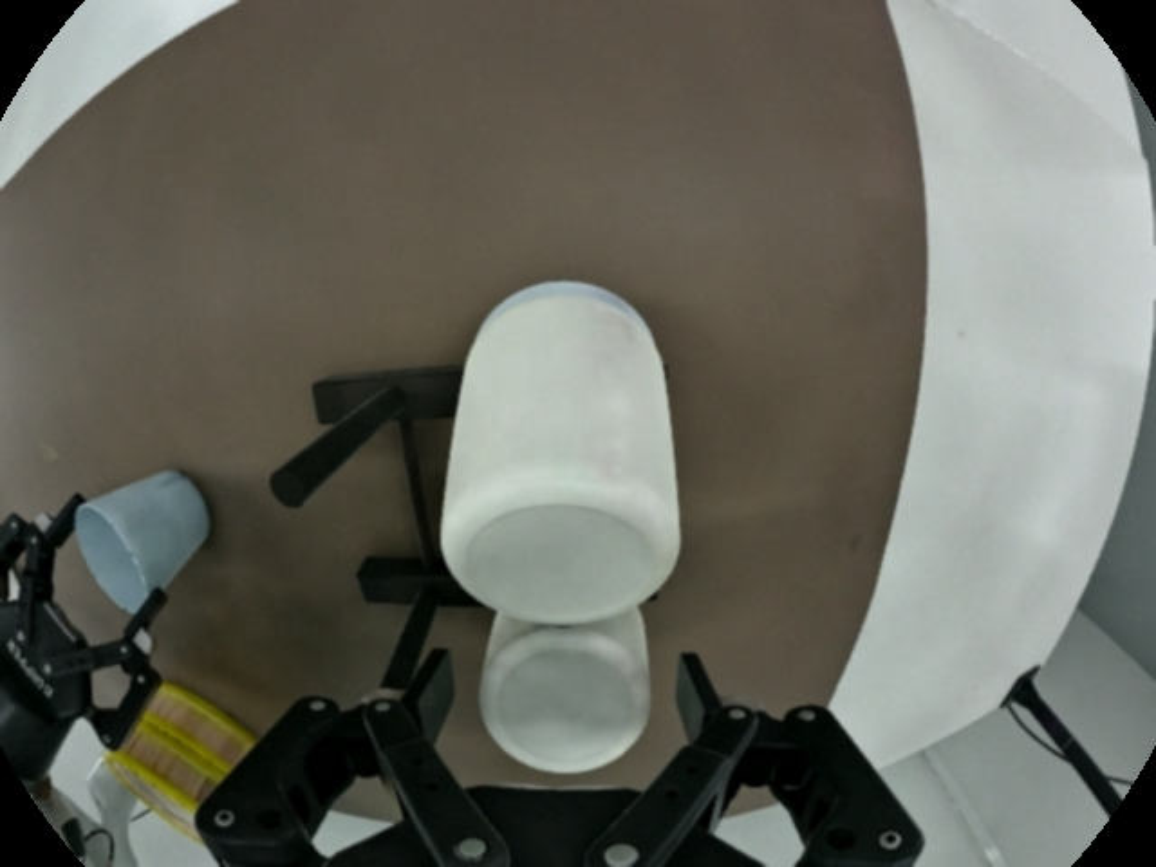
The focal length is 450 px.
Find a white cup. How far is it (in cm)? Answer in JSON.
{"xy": [559, 479], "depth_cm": 8.8}
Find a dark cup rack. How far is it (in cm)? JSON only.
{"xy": [380, 405], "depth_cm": 17.2}
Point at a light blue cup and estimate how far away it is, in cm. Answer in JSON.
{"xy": [152, 524], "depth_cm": 17.8}
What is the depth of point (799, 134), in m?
0.181
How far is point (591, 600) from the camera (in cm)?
11.0
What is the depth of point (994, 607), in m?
0.303
